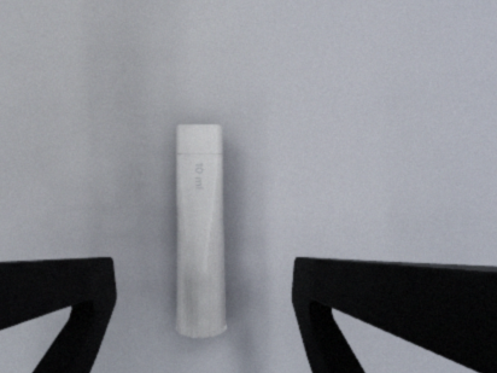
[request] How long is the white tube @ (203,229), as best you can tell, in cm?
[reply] 6.1 centimeters
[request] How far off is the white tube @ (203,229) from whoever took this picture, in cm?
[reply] 11.0 centimeters
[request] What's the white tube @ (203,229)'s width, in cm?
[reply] 1.9 centimeters
